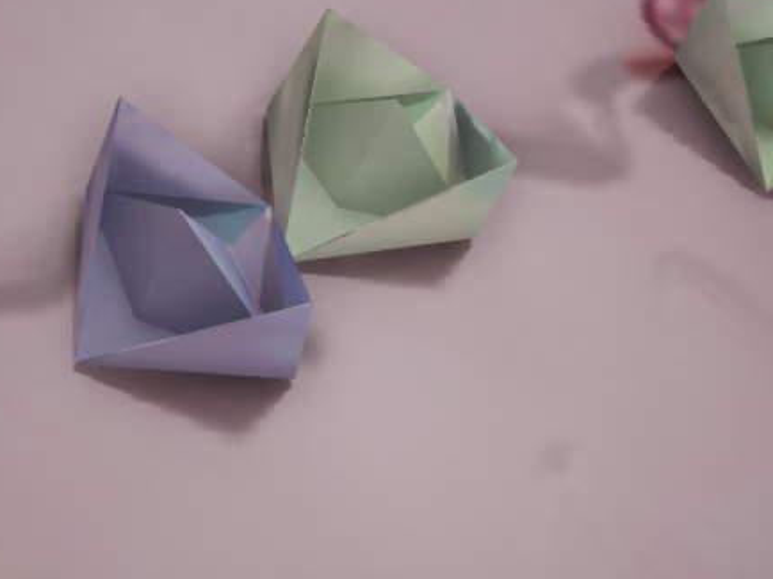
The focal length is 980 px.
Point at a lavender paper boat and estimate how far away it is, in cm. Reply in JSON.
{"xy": [182, 228], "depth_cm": 16.1}
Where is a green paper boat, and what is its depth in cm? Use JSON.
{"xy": [394, 123], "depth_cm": 18.1}
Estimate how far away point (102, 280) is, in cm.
17.9
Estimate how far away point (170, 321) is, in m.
0.17
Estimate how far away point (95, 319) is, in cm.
17.5
